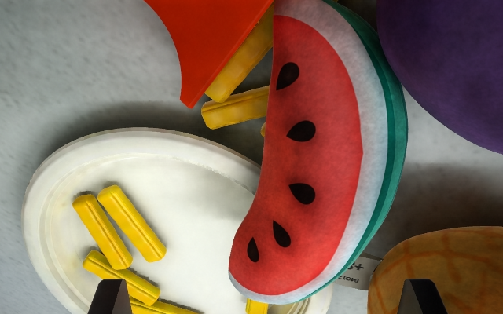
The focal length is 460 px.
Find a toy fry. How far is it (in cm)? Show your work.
Location: (97, 214)
Edges: (80, 196), (127, 268)
Span in pixels = sqrt((127 - 80)^2 + (268 - 196)^2) = 86 px
True span: about 5.3 cm
Distance from the camera = focal length * true span / span in pixels = 460 * 5.3 / 86 = 28.3 cm
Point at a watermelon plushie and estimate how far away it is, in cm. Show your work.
Location: (315, 141)
Edges: (301, 300), (352, 11)
Span in pixels = sqrt((352 - 301)^2 + (300 - 11)^2) = 293 px
True span: about 11.6 cm
Distance from the camera = focal length * true span / span in pixels = 460 * 11.6 / 293 = 18.2 cm
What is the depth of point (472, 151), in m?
0.211
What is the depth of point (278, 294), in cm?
19.8
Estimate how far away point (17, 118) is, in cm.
24.6
